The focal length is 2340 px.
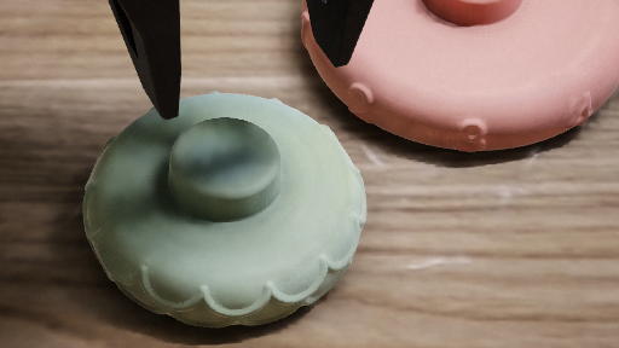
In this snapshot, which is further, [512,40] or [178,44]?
[512,40]

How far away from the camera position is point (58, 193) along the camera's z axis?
57.0cm

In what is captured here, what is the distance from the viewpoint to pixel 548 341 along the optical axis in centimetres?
54.4

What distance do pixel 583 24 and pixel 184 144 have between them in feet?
0.367

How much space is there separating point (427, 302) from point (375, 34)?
75 millimetres

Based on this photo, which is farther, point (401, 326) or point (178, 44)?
point (401, 326)

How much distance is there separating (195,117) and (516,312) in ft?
0.296

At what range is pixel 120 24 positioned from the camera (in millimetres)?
512

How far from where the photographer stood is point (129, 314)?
0.546m

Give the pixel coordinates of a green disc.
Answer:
(231, 173)

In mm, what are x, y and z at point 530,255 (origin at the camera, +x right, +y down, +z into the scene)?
(53, 20, 562)

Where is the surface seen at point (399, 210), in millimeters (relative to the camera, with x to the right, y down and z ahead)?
(22, 9, 570)

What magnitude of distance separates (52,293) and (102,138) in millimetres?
50

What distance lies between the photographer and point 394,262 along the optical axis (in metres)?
0.559

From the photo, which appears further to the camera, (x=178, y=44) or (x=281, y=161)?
(x=281, y=161)

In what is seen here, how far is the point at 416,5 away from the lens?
59.2 centimetres

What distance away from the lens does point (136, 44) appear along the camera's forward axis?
1.637ft

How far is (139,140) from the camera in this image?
559 millimetres
